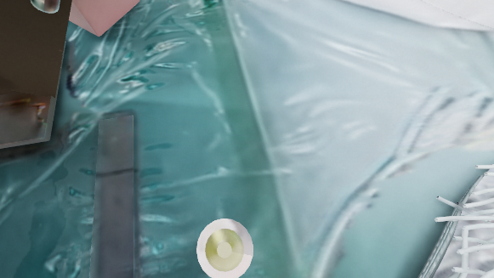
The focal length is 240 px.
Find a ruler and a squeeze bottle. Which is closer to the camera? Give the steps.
Ruler: pixel (110, 269), depth ≈ 20.8 cm
Squeeze bottle: pixel (230, 252), depth ≈ 11.1 cm
Comparison: 11.1 < 20.8
Closer to the camera: squeeze bottle
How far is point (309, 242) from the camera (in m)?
0.218
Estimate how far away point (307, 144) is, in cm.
25.7
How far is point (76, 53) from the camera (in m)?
0.311
